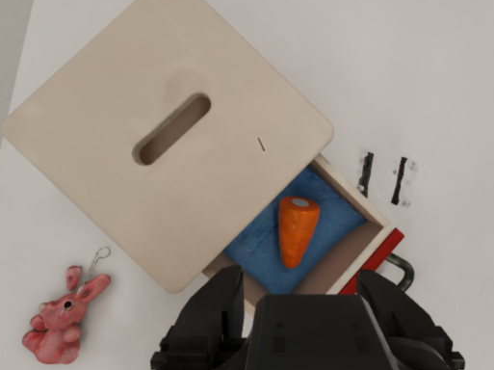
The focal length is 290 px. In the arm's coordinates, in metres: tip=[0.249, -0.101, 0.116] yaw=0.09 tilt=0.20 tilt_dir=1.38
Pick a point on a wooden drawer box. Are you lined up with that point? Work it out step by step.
Wooden drawer box: pixel (150, 93)
Spot straight below the gripper: (287, 248)
Error right in the image ≈ -0.091 m
Error up in the image ≈ 0.109 m
Image right, in the arm's axes = (cos(yaw), sin(yaw)) = (cos(0.09), sin(0.09)) = (0.996, 0.090)
Image up, in the arm's axes = (-sin(yaw), cos(yaw)) = (-0.090, 0.996)
Move = error right × image right + error up × image up = -0.091 × (0.996, 0.090) + 0.109 × (-0.090, 0.996) = (-0.100, 0.100) m
Goal = tip + move = (0.249, -0.101) + (-0.100, 0.100) = (0.149, -0.001) m
Length of the move = √((-0.100)² + 0.100²) = 0.141 m
Lined up (within 0.02 m)? 0.141 ≥ 0.02, so no
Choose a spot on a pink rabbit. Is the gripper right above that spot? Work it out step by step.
Pink rabbit: pixel (44, 347)
Spot straight below the gripper: (287, 248)
Error right in the image ≈ -0.209 m
Error up in the image ≈ -0.092 m
Image right, in the arm's axes = (cos(yaw), sin(yaw)) = (cos(0.09), sin(0.09)) = (0.996, 0.090)
Image up, in the arm's axes = (-sin(yaw), cos(yaw)) = (-0.090, 0.996)
Move = error right × image right + error up × image up = -0.209 × (0.996, 0.090) + (-0.092) × (-0.090, 0.996) = (-0.200, -0.110) m
Goal = tip + move = (0.249, -0.101) + (-0.200, -0.110) = (0.049, -0.211) m
Length of the move = √((-0.200)² + (-0.110)²) = 0.228 m
Lined up (within 0.02 m)? 0.228 ≥ 0.02, so no
